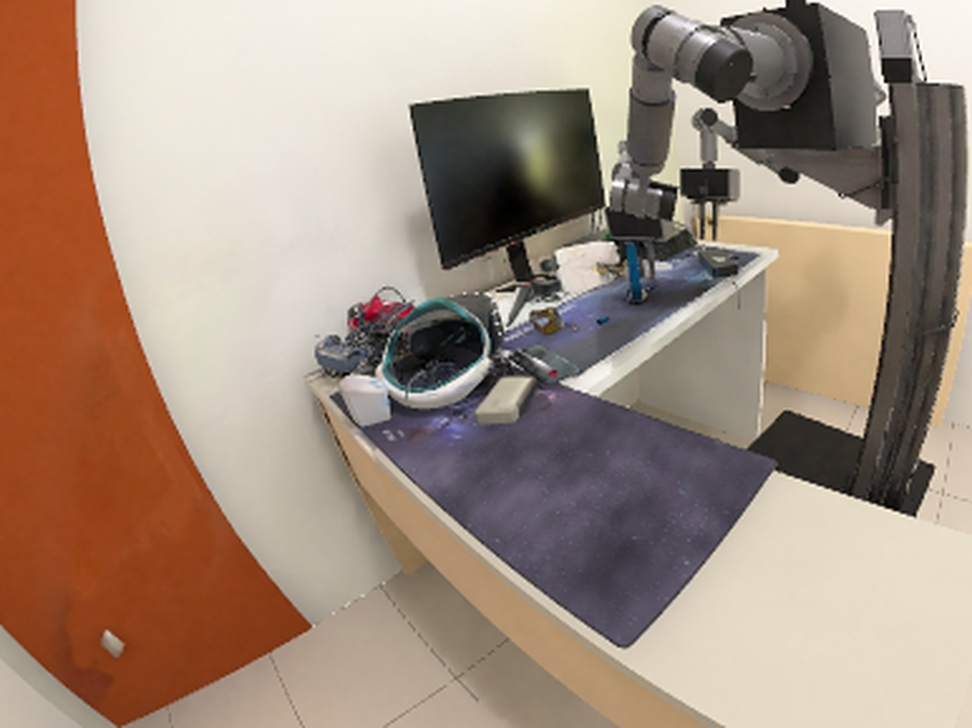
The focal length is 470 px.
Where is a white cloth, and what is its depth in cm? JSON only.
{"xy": [577, 265], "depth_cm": 130.7}
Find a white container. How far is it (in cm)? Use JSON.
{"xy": [363, 409], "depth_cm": 76.7}
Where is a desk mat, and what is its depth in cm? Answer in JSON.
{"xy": [640, 525], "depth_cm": 48.9}
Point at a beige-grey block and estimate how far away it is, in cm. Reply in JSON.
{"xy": [519, 391], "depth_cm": 76.9}
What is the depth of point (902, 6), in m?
0.96
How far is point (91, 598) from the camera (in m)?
0.65
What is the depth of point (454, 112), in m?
0.95
